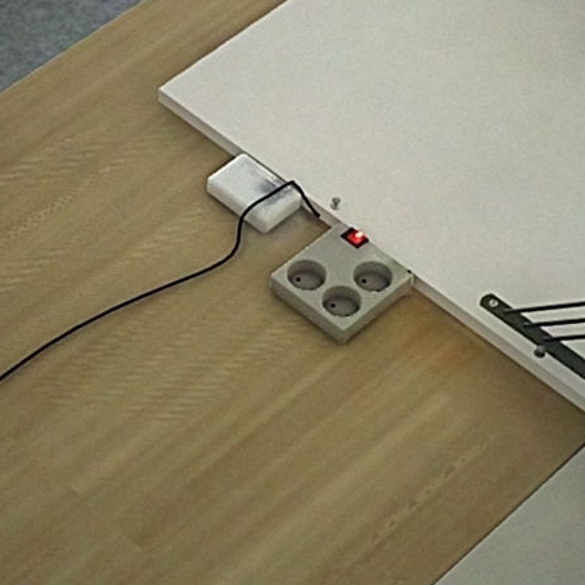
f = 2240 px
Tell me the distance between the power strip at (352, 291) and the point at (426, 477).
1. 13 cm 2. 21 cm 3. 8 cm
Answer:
2
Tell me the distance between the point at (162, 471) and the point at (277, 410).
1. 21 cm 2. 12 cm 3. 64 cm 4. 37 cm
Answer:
2
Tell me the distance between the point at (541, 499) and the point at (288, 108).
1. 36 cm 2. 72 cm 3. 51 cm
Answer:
3
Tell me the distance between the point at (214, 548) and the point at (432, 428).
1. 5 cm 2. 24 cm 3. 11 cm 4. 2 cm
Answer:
2
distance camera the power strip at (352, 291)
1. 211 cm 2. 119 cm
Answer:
1
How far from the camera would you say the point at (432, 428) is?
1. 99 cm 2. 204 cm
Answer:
2
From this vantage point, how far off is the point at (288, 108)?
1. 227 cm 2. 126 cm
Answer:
1
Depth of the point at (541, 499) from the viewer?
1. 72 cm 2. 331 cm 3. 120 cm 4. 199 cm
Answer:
4
